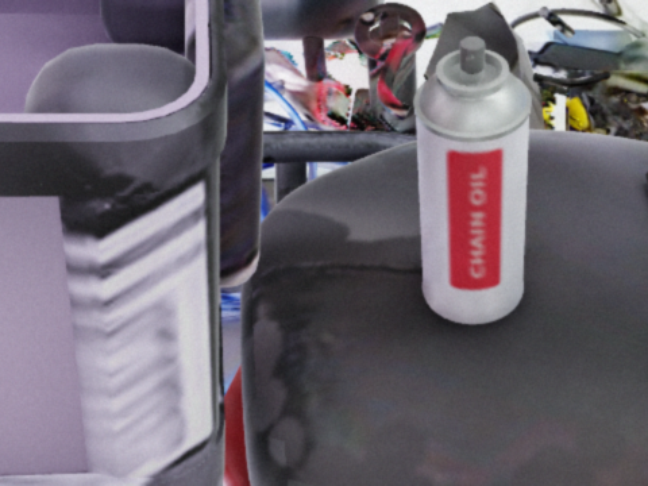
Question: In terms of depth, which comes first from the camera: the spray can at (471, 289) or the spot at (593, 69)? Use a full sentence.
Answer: In the comparison between the spray can at (471, 289) and the spot at (593, 69), the closer to the camera is the spray can at (471, 289).

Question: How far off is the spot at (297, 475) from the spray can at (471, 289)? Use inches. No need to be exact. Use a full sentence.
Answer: The distance separating the spray can at (471, 289) and the spot at (297, 475) is roughly 5 inches.

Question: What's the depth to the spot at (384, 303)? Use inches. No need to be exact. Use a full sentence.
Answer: In camera coordinates, the spot at (384, 303) has a depth of 25 inches.

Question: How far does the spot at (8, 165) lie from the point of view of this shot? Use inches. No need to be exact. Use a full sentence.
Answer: In camera coordinates, the spot at (8, 165) has a depth of 14 inches.

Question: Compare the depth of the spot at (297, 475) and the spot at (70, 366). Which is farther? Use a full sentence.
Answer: Of the two, the spot at (297, 475) and the spot at (70, 366), the farther is the spot at (297, 475).

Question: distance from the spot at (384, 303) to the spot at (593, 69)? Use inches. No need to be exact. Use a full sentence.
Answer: The spot at (384, 303) and the spot at (593, 69) are 64 inches apart.

